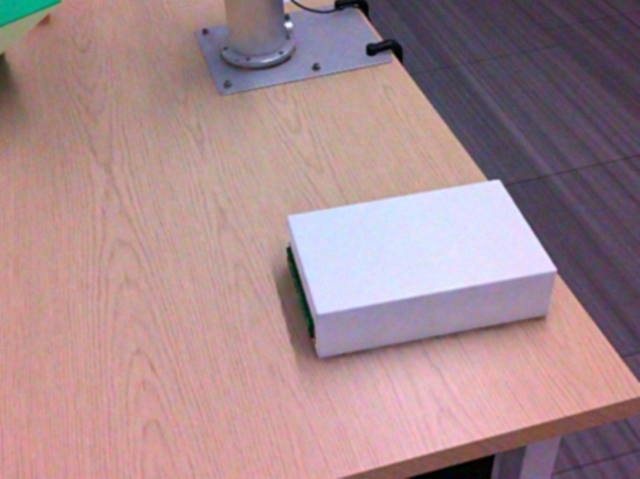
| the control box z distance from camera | 36.2 inches. |
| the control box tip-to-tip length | 10.7 inches. |
